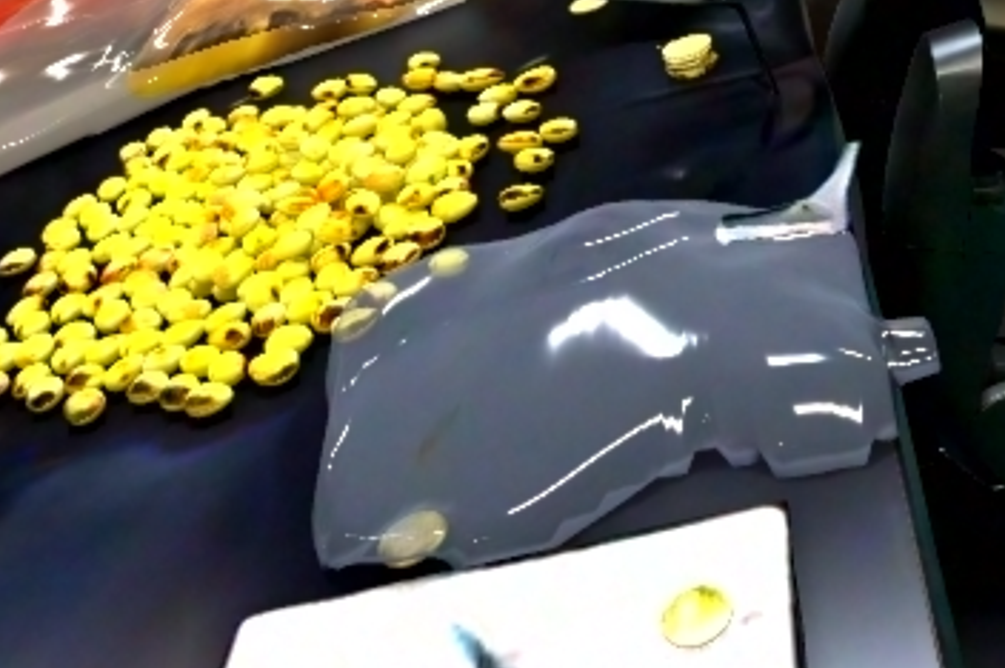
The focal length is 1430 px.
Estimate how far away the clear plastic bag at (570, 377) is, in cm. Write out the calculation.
Real size ≈ 25.7 cm
Opposite edges: (323, 444), (867, 298)
Apparent size = √((867 − 323)² + (444 − 298)²) = 563 px
Depth = focal length × real size / apparent size = 1430 × 25.7 / 563 = 65.3 cm
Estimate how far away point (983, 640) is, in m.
1.41
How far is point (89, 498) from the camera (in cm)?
73.0
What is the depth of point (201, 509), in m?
0.69
